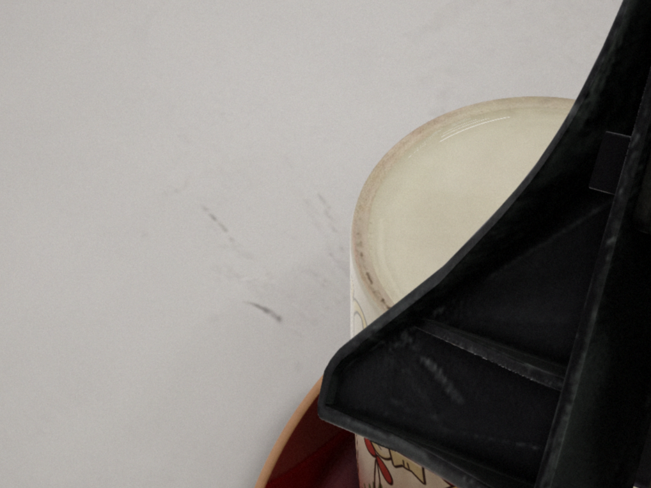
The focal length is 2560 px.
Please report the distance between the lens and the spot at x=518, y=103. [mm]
716 millimetres

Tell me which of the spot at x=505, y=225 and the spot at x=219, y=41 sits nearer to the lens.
The spot at x=505, y=225

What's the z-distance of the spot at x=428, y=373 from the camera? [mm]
480 millimetres

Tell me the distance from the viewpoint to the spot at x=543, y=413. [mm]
457 millimetres

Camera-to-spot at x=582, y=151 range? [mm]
447 millimetres

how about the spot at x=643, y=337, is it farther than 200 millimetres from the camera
Yep

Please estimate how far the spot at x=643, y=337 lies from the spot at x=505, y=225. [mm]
38 millimetres

